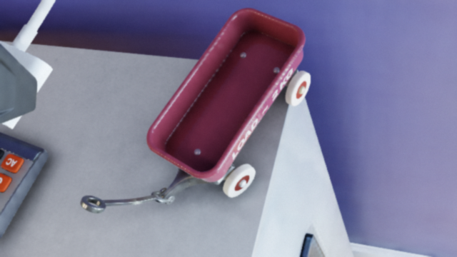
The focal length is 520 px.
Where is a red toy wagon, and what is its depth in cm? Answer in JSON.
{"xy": [263, 68], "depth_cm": 29.8}
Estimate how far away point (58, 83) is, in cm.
37.0
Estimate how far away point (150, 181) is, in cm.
31.7
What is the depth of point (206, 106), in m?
0.297
